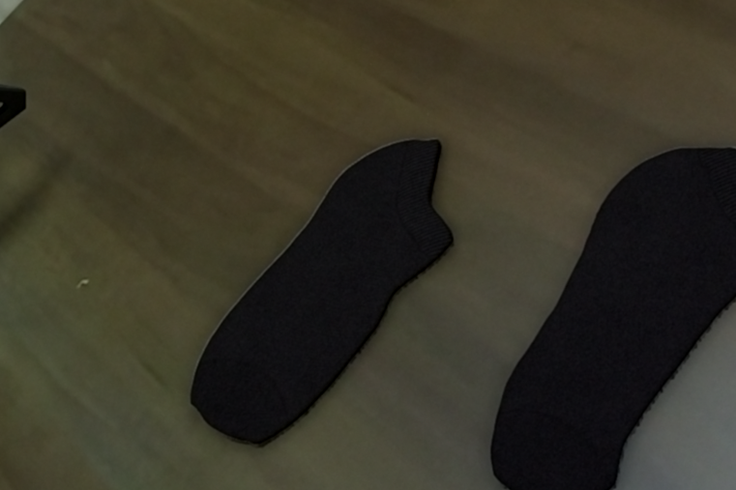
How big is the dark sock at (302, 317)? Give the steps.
Real size ≈ 19.3 cm
Edge pixels: (210, 426), (440, 157)
Size in pixels = √((440 − 210)² + (426 − 157)²) = 354 px
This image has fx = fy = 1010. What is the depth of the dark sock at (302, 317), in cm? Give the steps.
Depth = focal length × real size ÷ size in pixels = 1010 × 19.3 ÷ 354 = 55.1 cm
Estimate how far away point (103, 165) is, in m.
0.68
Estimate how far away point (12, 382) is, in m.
0.62
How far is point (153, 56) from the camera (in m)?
0.71
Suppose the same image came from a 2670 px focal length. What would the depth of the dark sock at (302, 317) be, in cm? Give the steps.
Depth = focal length × real size ÷ size in pixels = 2670 × 19.3 ÷ 354 = 145.6 cm
